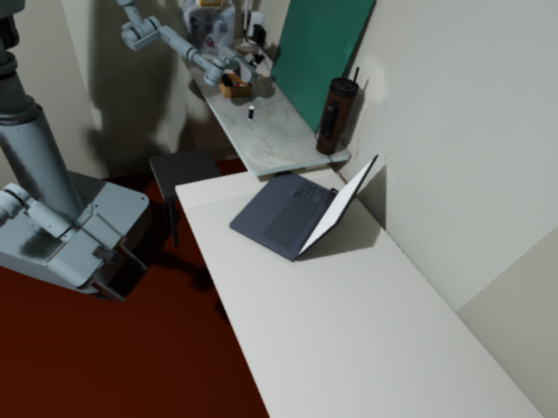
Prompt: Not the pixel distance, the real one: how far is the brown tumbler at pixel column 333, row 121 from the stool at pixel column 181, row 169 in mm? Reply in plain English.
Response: That's roughly 834 mm.

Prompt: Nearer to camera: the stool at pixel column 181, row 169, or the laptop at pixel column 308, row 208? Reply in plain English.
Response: The laptop is closest.

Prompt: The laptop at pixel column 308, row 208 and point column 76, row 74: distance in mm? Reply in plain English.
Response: ~1380 mm

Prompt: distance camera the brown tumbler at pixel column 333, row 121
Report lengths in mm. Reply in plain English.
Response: That's 1187 mm.

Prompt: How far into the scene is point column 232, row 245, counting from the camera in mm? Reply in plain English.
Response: The camera is 1039 mm from point column 232, row 245.

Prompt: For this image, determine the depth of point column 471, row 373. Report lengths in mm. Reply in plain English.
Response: The depth is 882 mm.

